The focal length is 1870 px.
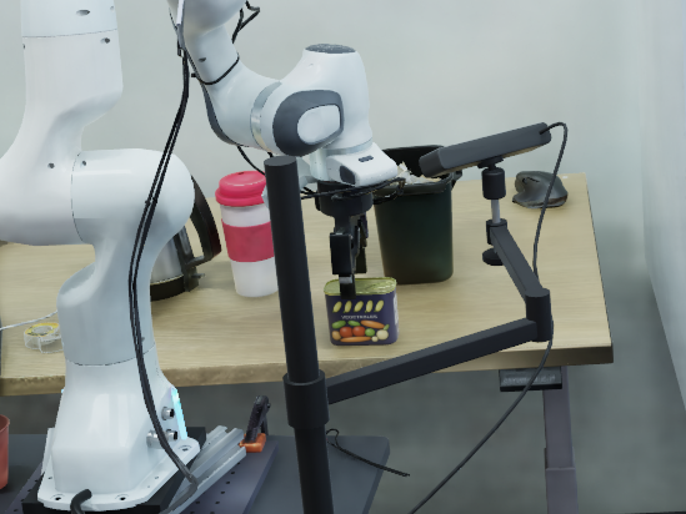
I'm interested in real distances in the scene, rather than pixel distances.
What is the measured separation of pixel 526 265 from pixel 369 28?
47.83 inches

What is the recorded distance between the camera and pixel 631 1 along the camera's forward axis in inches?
126.16

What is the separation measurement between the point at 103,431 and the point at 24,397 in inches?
56.02

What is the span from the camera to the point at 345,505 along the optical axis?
226.8 cm

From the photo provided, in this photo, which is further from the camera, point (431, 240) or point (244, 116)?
point (431, 240)

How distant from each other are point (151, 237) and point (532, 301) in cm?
45.0

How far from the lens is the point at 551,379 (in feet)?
8.357

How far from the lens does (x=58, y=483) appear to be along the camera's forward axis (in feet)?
7.188

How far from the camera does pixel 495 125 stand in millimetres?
3301

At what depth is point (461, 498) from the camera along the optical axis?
357.1cm

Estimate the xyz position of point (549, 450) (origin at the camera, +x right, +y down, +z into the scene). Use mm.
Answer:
(333, 314, 3021)

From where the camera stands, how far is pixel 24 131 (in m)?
2.149

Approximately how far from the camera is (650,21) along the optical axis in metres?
2.811

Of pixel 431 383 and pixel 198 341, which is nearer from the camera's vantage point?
pixel 198 341

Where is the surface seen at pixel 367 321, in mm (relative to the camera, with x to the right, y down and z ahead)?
(35, 89, 2589)

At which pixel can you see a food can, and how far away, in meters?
(367, 327), 2.593 meters

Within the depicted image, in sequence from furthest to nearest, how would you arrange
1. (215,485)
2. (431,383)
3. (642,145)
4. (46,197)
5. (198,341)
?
(431,383) > (642,145) > (198,341) > (215,485) > (46,197)

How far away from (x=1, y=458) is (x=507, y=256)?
2.338 ft
